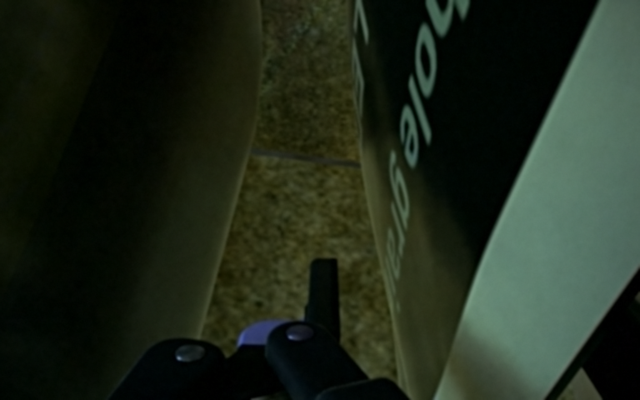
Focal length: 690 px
- Find the depth of the spot at <142, 191>.
1: 430 mm
2: 224 mm
3: 826 mm
- 2: 224 mm
- Could you check which is nearer to the camera, the spot at <158, 273> or the spot at <231, 321>?
1: the spot at <158, 273>
2: the spot at <231, 321>
- 1: the spot at <158, 273>
- Range to the spot at <185, 174>?
1: 728 mm
2: 264 mm
3: 370 mm
4: 519 mm
- 2: 264 mm
- Not the pixel distance, the real one: how far is the spot at <185, 174> from the spot at <142, 191>?
1: 41 mm
2: 172 mm
3: 84 mm
- 1: 41 mm
- How far is the spot at <163, 200> from me, looking through this camera?
1: 241 mm
2: 663 mm
3: 145 mm
4: 400 mm
- 1: 241 mm
- Is the spot at <562, 260> less than 60 mm away from where the picture was taken?
1: Yes
2: No
- 2: No
- I'd like the distance from the camera to the spot at <282, 342>.
1: 117 mm
2: 75 mm
- 1: 117 mm
- Estimate the true distance between the spot at <282, 342> and the spot at <163, 200>.
1: 136 mm
2: 64 mm
- 1: 136 mm
